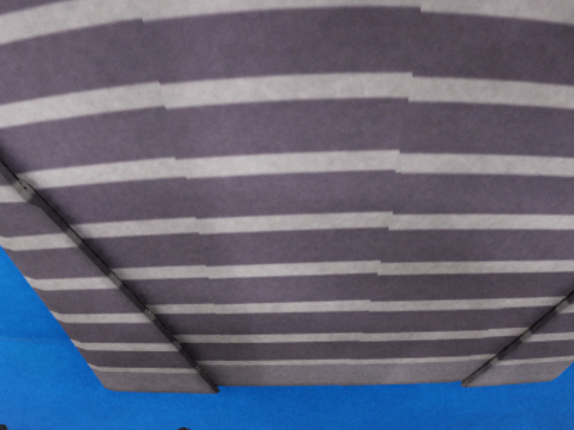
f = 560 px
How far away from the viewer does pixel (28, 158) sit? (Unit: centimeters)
About 14.5 cm

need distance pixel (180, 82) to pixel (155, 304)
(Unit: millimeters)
About 107 mm

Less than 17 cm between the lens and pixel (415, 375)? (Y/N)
N

